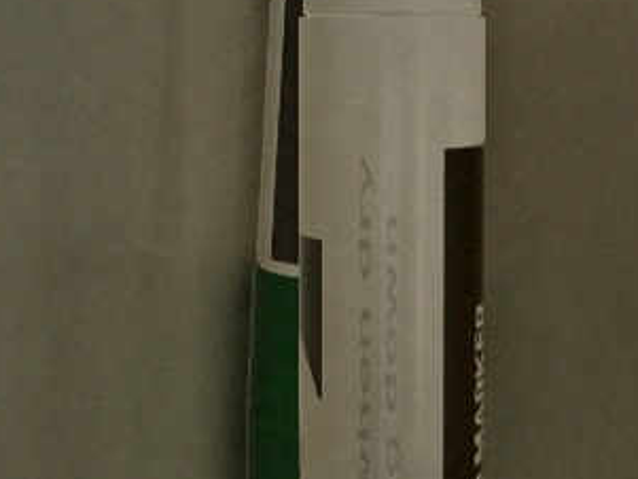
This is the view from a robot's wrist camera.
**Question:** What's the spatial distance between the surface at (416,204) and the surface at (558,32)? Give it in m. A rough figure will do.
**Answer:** 0.06

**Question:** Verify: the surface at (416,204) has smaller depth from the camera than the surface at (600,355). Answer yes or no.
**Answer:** yes

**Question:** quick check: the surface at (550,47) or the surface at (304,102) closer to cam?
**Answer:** surface at (304,102)

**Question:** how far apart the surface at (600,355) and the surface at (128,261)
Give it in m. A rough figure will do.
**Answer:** 0.06

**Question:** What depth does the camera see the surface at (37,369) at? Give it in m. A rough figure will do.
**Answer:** 0.15

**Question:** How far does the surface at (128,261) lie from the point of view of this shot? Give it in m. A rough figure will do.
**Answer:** 0.16

